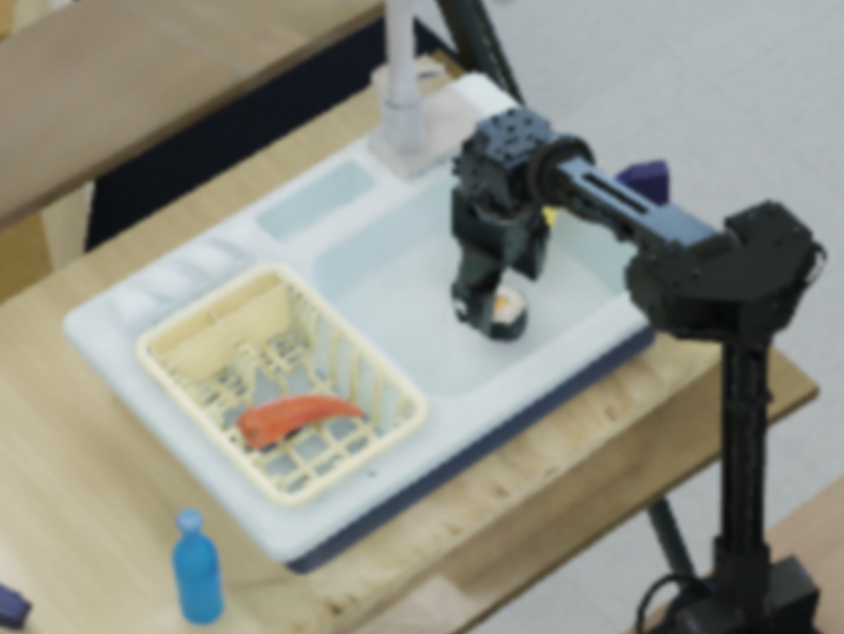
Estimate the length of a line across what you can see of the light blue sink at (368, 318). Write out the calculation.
Actual span ≈ 25.5 cm
Endpoints: (280, 186), (468, 468)
Apparent span = √((468 - 280)² + (468 - 186)²) = 339 px
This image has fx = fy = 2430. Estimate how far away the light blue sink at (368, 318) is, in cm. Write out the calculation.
Distance = focal length × actual span / apparent span = 2430 × 25.5 / 339 = 182.8 cm
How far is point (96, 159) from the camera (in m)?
1.804
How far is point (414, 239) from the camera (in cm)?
181.1
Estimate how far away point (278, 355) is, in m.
1.736
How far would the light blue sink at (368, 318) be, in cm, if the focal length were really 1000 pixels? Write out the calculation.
Distance = focal length × actual span / apparent span = 1000 × 25.5 / 339 = 75.2 cm
